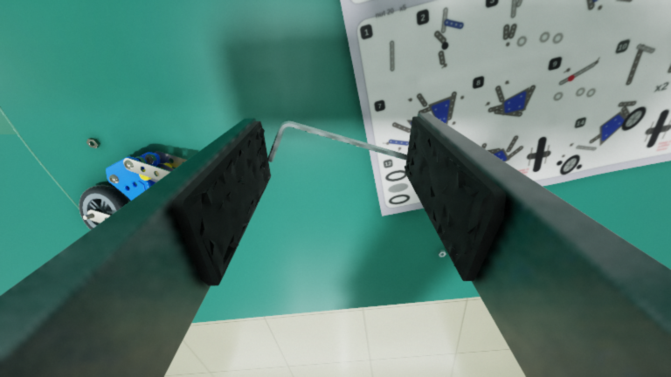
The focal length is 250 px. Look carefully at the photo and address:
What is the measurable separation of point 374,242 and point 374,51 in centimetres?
13.2

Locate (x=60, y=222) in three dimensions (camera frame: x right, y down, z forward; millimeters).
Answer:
(-203, 25, 182)

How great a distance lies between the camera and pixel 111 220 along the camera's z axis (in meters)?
0.04

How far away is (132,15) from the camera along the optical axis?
0.12 meters

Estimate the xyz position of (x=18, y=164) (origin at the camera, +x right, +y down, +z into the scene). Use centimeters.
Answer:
(-20.3, -1.5, 15.8)

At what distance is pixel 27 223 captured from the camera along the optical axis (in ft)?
0.60

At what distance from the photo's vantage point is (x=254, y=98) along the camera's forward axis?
0.452 ft

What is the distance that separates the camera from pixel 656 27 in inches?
4.69

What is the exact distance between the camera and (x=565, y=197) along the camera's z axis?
173 millimetres

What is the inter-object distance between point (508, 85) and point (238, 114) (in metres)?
0.15

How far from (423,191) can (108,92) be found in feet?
0.57

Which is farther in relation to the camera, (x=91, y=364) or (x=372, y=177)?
(x=372, y=177)

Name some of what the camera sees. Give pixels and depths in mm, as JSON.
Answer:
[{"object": "silver hex key", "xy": [357, 142], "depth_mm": 87}]

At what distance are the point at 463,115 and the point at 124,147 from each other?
0.672ft

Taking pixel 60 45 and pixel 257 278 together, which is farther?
pixel 257 278

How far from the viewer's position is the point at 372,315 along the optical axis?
148.8 centimetres

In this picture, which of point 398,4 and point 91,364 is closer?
point 91,364

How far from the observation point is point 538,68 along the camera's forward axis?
12.8cm
